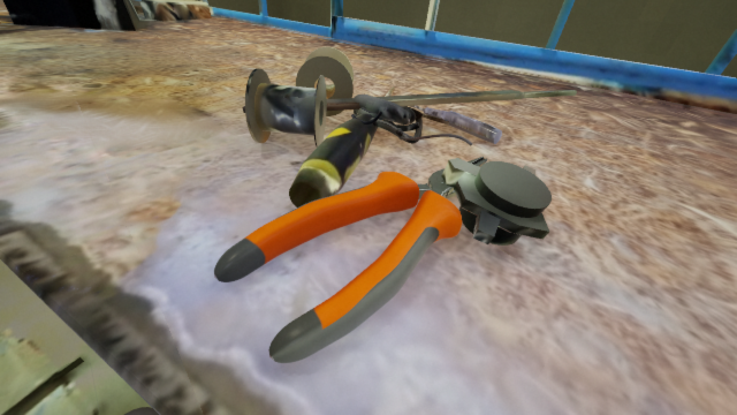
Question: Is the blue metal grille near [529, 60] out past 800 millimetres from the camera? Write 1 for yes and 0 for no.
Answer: 0

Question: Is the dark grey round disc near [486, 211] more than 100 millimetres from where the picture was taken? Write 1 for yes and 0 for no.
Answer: 1

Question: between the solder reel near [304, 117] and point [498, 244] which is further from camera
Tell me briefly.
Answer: The solder reel near [304, 117] is further.

